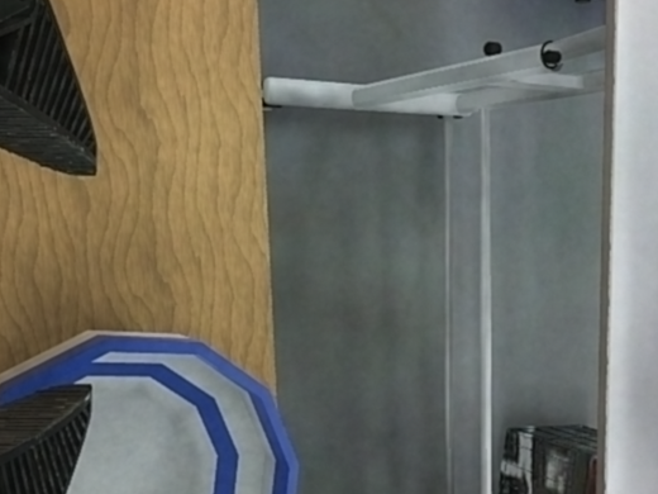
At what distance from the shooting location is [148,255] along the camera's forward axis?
28.7cm

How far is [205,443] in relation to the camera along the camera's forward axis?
27.4cm

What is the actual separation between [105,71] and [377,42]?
1.273 m

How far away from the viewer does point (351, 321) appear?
147.9cm

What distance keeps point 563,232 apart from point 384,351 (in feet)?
2.028

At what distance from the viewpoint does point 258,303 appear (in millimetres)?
316

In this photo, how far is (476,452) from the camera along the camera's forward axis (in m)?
1.699

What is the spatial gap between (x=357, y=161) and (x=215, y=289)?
46.76 inches

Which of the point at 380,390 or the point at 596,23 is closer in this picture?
the point at 380,390

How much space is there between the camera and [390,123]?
1515 millimetres

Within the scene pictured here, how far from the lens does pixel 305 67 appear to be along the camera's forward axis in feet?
4.582

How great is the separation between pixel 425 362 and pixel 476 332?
163 mm

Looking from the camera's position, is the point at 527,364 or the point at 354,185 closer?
the point at 354,185

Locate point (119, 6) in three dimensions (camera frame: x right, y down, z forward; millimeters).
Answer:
(-78, -89, 278)

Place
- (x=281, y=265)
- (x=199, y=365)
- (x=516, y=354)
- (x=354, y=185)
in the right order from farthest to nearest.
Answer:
(x=516, y=354) → (x=354, y=185) → (x=281, y=265) → (x=199, y=365)

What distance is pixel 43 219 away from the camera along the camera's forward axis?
0.870 feet

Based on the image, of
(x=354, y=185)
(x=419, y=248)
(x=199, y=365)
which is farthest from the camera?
(x=419, y=248)

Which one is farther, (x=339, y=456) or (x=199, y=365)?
(x=339, y=456)

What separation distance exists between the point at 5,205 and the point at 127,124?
5.4 centimetres

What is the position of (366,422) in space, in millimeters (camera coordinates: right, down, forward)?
(78, 365, 1512)

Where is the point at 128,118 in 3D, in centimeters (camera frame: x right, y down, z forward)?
(-7.6, -4.8, 28.1)

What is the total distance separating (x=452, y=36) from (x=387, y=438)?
0.872 meters

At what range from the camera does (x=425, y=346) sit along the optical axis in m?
1.596
